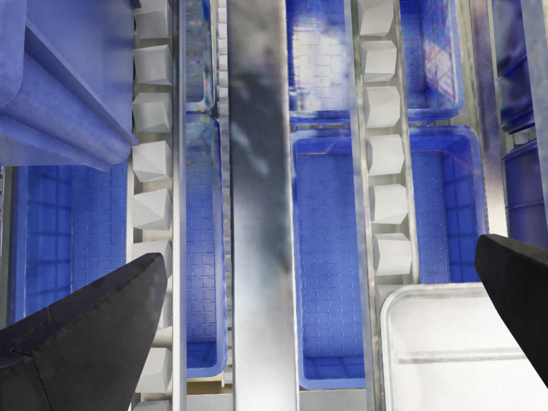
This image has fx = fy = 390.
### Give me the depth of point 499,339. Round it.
0.27 m

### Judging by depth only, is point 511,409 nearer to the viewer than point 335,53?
Yes

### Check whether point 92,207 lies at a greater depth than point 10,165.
Yes

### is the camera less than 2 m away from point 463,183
Yes

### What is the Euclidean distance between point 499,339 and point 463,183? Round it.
0.57 m

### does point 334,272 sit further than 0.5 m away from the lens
Yes

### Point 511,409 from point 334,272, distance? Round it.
0.56 m

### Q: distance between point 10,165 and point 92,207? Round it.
0.59 m

